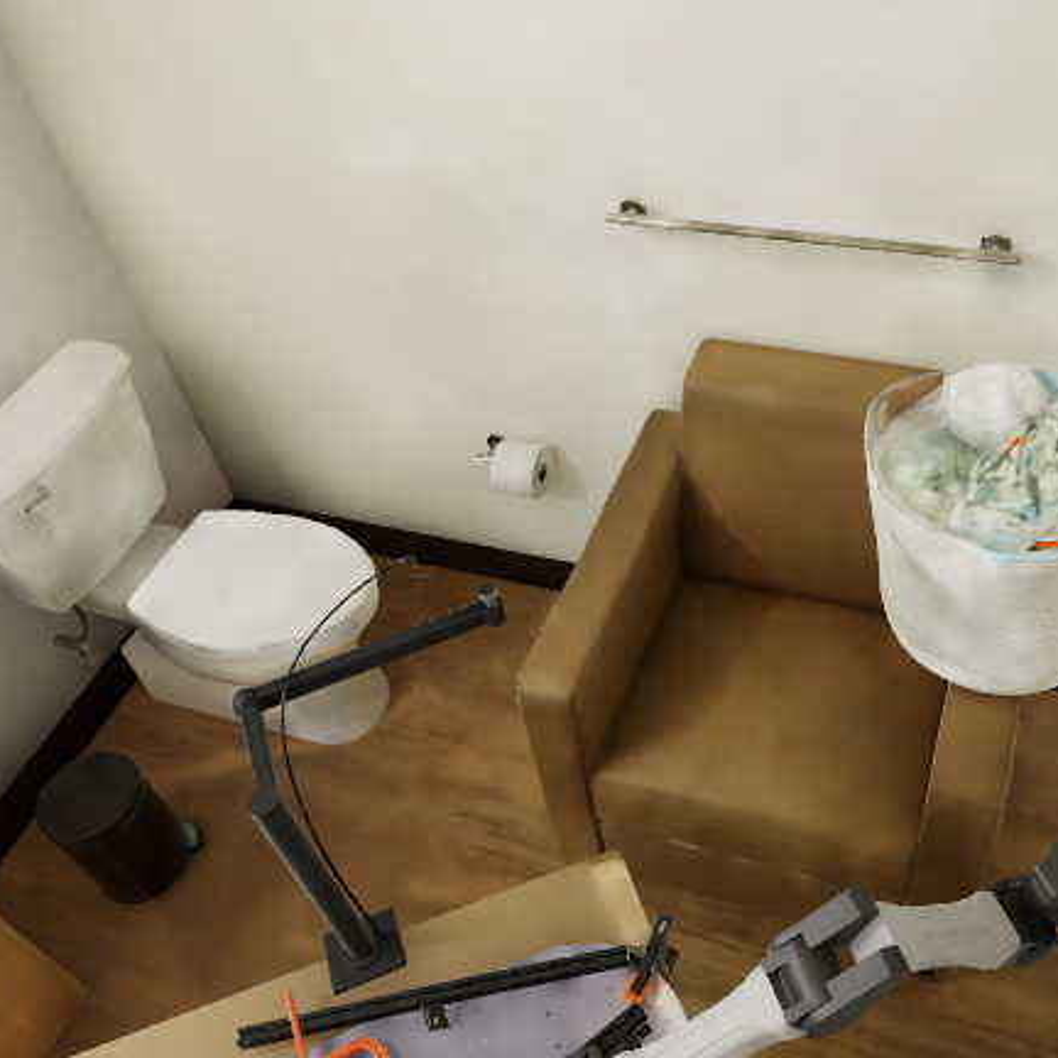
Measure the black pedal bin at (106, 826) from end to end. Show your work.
Physical size ~ 34.9 cm
Endpoints: (59, 770), (176, 883)
Apparent size = sqrt((176 - 59)**2 + (883 - 770)**2) = 163 px
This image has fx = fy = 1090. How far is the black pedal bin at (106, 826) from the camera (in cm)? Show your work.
Distance from the camera = focal length * physical size / apparent size = 1090 * 34.9 / 163 = 233.4 cm
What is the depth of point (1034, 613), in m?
1.492
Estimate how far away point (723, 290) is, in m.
1.981
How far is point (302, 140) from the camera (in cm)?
203.3
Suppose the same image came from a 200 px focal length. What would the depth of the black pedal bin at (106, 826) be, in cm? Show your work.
Distance from the camera = focal length * physical size / apparent size = 200 * 34.9 / 163 = 42.8 cm
